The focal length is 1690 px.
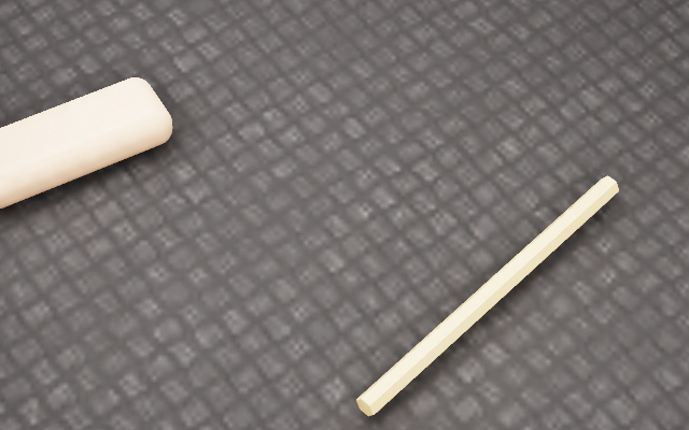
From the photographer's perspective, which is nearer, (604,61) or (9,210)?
(9,210)

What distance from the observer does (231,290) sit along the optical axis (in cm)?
45.1

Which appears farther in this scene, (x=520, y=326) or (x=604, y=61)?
(x=604, y=61)

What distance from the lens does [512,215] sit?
47.2 centimetres

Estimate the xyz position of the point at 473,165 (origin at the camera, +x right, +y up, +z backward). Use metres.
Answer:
(0.037, 0.014, -0.482)

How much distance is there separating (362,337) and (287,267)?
0.097 feet

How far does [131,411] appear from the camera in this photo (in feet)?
1.40

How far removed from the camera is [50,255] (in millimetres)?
455

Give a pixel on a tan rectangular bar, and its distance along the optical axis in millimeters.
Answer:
(113,116), 470 millimeters

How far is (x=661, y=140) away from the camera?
491 millimetres

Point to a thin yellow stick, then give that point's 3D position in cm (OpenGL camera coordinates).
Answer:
(423,357), at (2.0, -3.7, -43.4)

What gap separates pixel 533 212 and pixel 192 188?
0.10 meters

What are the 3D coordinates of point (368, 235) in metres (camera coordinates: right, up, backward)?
(0.007, -0.006, -0.465)

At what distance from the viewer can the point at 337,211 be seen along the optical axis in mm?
469

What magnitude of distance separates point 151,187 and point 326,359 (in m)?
0.07

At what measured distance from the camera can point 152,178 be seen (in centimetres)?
47.3

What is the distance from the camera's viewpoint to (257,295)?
17.75 inches
